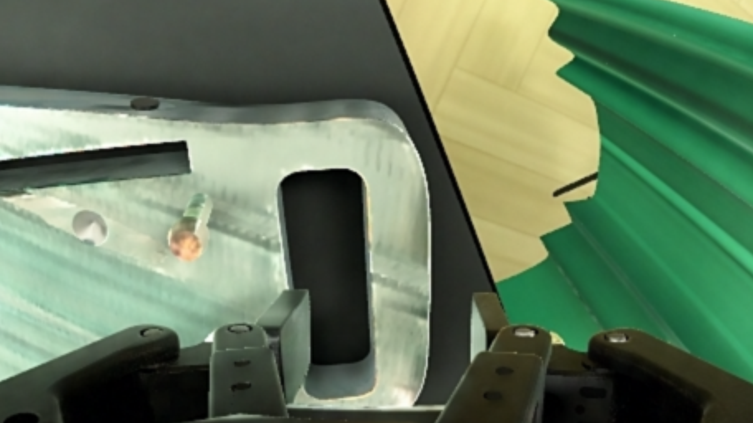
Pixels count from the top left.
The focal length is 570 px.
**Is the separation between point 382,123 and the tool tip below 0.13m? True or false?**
True

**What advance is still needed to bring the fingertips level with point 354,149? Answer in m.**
0.011m

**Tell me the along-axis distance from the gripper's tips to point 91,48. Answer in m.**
0.006m

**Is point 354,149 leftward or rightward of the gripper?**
Left

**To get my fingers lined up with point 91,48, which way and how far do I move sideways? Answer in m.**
Left: 0.097m

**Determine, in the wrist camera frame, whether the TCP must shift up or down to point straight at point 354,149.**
Up

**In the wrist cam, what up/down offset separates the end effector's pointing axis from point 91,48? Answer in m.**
Up: 0.084m

